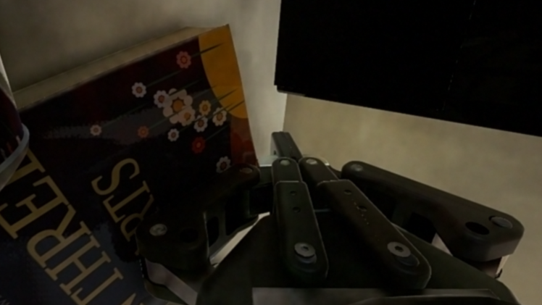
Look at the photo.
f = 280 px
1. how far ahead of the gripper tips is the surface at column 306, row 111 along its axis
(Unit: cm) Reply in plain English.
7.0 centimeters ahead.
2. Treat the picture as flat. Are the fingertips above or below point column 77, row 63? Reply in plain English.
In the picture, the fingertips are below point column 77, row 63.
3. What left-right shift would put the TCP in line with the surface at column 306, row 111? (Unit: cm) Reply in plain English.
That's 3.5 centimeters right.
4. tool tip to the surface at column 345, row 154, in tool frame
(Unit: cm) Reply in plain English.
The fingertips need to go 6.0 centimeters right, 2.5 centimeters down and 3.7 centimeters forward.
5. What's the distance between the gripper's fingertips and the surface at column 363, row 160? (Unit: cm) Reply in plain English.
About 7.9 centimeters from the surface at column 363, row 160.
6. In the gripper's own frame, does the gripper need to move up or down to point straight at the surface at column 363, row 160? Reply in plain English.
In the end effector's frame, pointing straight at the surface at column 363, row 160 requires the gripper to move down.
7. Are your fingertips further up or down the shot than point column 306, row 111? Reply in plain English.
The fingertips are further down in the shot.
